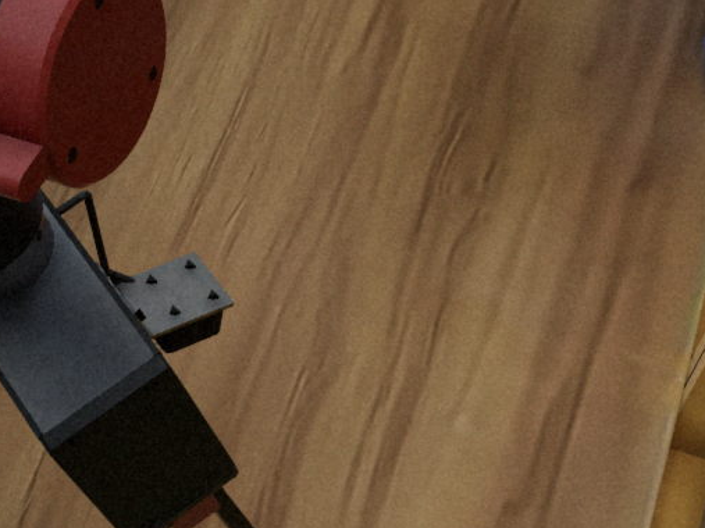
How far away does the surface at (310, 231) sit from the point where this was shot (inches)?
~39.8 inches

Judging from the image, how far is the surface at (310, 231) from the surface at (462, 29) (inches)?
~7.4 inches

From this vantage point, how far off is the surface at (355, 46) (inches)?
~43.0 inches

How far away from the viewer does the surface at (638, 403) sit (inches)?
~38.2 inches

Estimate the camera's range to the surface at (335, 124). Give it in inches.
~41.6 inches

Which sits further from the lens, the surface at (56, 221) or the surface at (462, 29)?
the surface at (462, 29)

camera to the surface at (184, 92) distance pls
Give it in inches.
~41.7 inches

